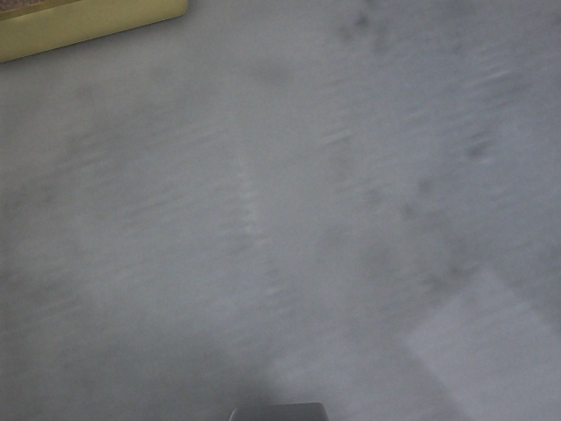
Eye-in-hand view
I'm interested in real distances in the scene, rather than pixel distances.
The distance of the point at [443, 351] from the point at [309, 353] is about 0.036 m.
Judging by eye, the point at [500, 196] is 0.144 m from the camera.
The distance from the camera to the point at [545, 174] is 0.145 m.
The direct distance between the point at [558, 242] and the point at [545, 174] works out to 0.019 m.
